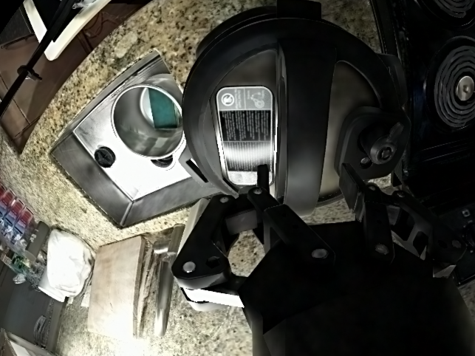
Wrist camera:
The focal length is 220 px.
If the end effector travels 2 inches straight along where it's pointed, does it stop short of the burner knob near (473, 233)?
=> no
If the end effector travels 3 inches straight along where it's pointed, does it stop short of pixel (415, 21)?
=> yes
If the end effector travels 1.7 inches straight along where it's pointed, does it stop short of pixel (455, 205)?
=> yes
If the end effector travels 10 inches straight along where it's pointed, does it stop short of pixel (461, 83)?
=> no
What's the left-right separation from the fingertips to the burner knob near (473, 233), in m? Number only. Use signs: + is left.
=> -0.344
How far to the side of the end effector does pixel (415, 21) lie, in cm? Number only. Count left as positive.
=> -22.2
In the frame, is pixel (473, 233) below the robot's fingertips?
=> yes
